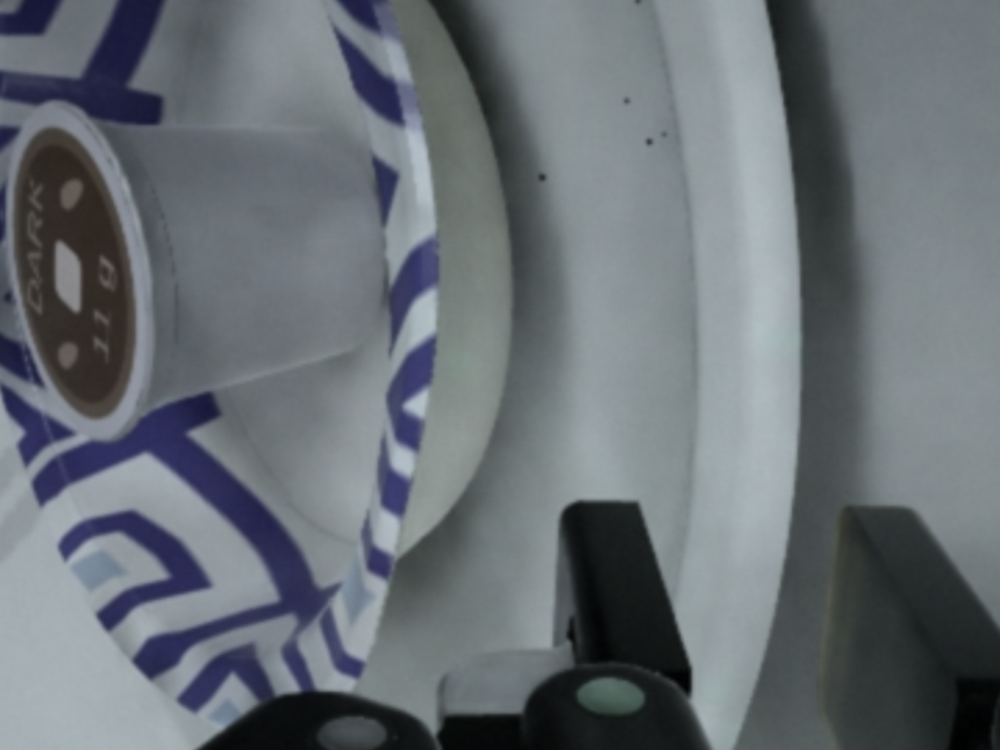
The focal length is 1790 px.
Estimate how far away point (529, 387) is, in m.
0.258
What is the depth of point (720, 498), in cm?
19.9
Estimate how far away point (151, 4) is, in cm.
30.1
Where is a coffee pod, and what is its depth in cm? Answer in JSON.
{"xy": [140, 270], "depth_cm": 24.7}
